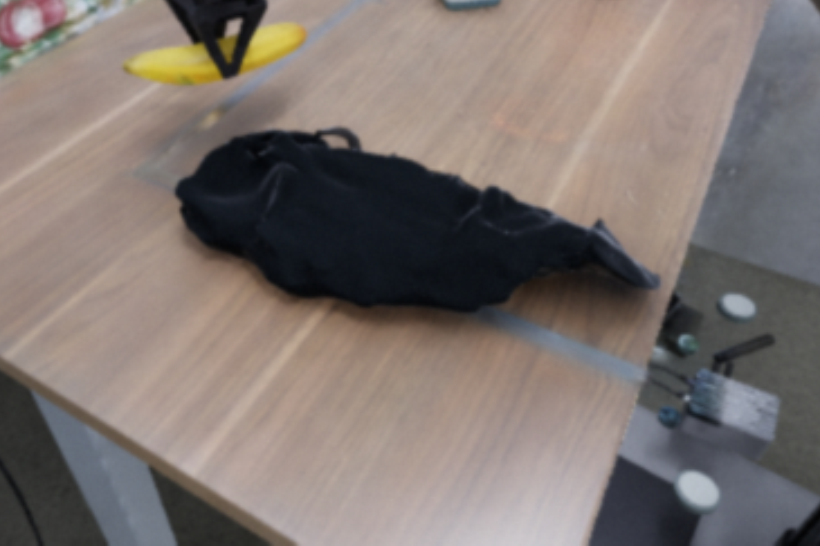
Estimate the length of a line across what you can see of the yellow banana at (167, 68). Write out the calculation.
Actual span ≈ 7.7 cm
Opposite edges: (129, 74), (213, 62)
Apparent span = sqrt((213 - 129)^2 + (74 - 62)^2) = 85 px
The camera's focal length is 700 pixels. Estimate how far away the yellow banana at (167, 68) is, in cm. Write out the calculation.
Distance from the camera = focal length * actual span / apparent span = 700 * 7.7 / 85 = 63.4 cm
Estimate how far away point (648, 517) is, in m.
1.069
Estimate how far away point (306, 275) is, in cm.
52.2
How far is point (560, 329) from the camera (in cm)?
51.2
